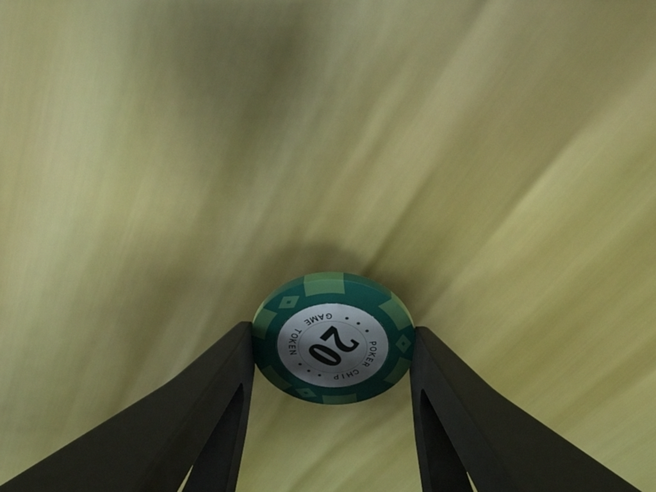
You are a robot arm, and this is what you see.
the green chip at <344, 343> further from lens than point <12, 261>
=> No.
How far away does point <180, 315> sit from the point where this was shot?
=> That's 14.6 cm.
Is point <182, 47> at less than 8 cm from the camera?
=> No.
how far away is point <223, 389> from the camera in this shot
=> Its depth is about 8.5 cm.
